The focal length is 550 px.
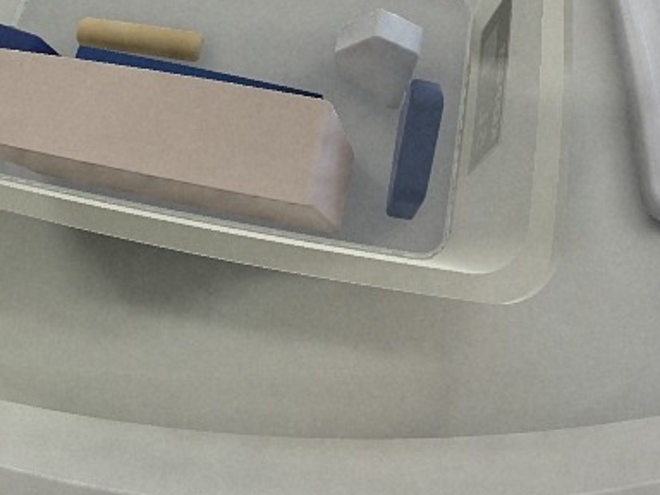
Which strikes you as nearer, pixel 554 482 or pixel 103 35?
pixel 554 482

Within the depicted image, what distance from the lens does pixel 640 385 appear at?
0.280 meters

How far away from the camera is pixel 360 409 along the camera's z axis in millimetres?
281

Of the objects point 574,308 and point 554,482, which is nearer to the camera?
point 554,482

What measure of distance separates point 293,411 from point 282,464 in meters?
0.053

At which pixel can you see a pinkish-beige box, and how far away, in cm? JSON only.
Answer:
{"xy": [171, 116], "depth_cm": 21.5}

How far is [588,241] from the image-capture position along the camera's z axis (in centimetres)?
28.8

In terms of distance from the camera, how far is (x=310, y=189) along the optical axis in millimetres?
215

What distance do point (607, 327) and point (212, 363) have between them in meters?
0.217

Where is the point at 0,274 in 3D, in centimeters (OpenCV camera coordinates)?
(-19.5, 2.1, 28.9)

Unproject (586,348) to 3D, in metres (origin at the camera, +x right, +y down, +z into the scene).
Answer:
(0.141, 0.059, 0.283)

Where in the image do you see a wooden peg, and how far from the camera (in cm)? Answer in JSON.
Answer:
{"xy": [160, 38], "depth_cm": 28.7}

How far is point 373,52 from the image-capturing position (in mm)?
250

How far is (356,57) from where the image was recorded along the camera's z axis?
0.853 feet

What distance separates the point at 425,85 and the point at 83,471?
0.217m

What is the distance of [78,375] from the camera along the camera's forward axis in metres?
0.284

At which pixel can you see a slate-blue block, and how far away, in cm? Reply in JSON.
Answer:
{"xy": [416, 105], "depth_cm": 23.1}

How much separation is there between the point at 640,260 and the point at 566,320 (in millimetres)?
59

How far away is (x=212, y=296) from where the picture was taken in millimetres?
288
